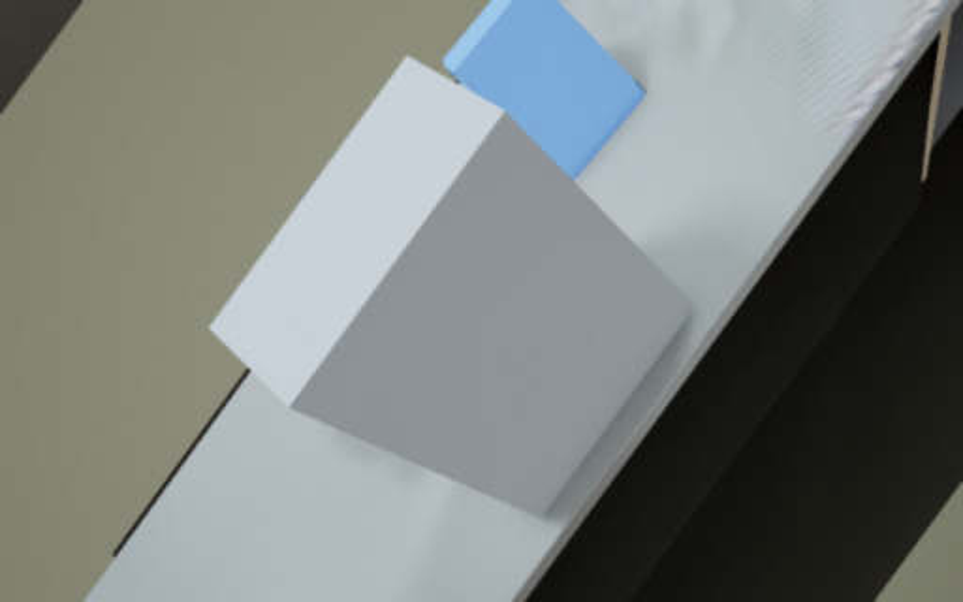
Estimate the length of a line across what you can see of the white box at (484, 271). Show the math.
Real size ≈ 20.0 cm
Edge pixels: (362, 440), (560, 168)
Apparent size = √((560 - 362)² + (440 - 168)²) = 336 px
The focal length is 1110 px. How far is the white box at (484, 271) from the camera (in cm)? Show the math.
Depth = focal length · real size / apparent size = 1110 · 20.0 / 336 = 66.1 cm
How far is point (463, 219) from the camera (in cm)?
62.3
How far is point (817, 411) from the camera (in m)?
1.290
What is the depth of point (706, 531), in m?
1.248
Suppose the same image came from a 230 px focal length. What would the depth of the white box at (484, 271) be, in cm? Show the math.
Depth = focal length · real size / apparent size = 230 · 20.0 / 336 = 13.7 cm
